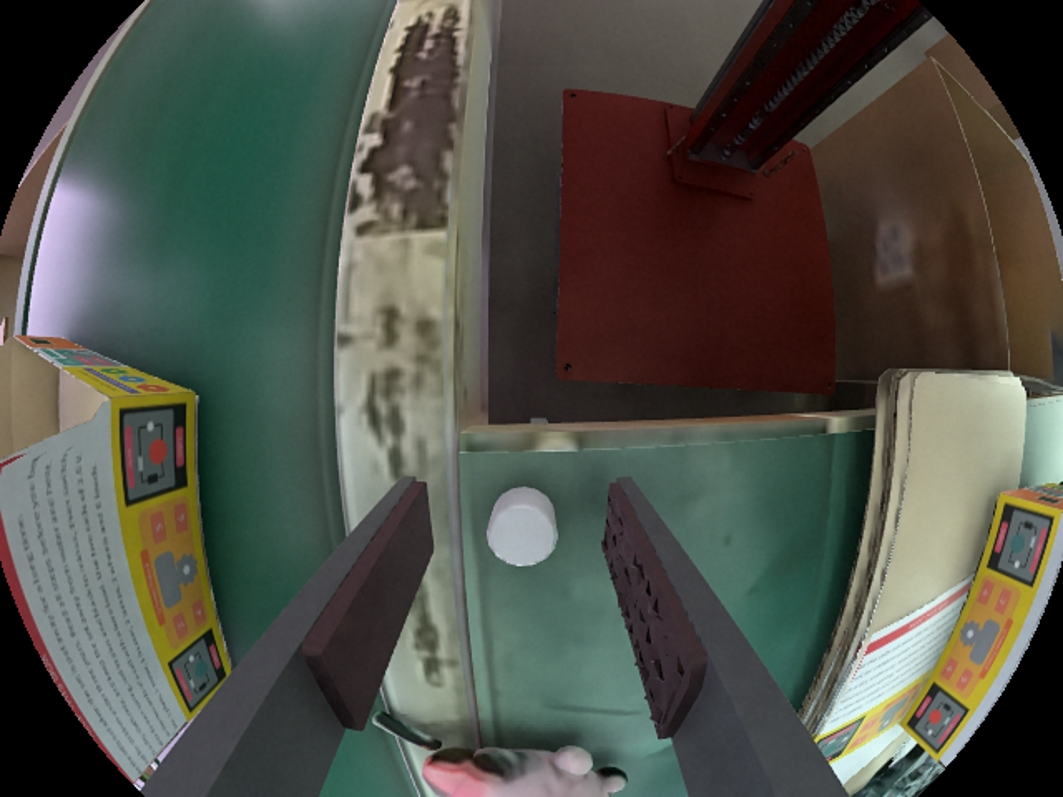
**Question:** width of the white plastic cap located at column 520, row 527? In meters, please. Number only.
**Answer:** 0.017

